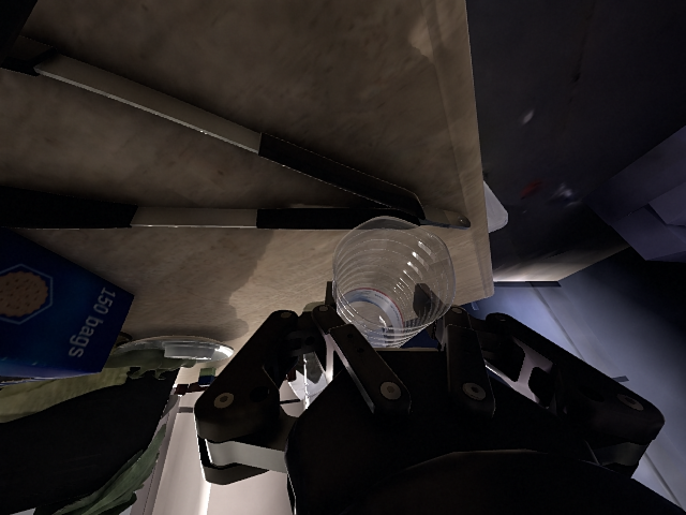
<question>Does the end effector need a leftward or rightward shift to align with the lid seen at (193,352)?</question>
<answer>left</answer>
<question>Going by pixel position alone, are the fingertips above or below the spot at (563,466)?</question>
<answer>above</answer>
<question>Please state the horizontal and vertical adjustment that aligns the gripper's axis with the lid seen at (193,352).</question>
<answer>25.9 centimetres left and 17.6 centimetres down</answer>
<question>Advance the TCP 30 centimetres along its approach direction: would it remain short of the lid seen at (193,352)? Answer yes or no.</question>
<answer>no</answer>
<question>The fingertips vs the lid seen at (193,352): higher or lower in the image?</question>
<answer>higher</answer>
